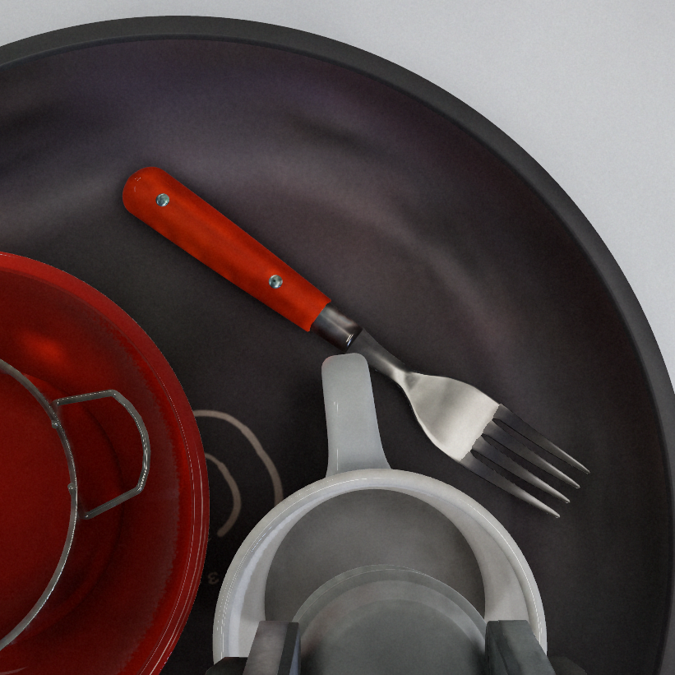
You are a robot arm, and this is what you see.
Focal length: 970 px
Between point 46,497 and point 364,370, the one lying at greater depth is point 46,497.
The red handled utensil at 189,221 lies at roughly 34.3 centimetres from the camera.
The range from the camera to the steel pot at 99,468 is 30.2 centimetres.
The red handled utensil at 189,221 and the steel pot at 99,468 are 9.4 centimetres apart.
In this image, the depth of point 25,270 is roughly 29.5 centimetres.
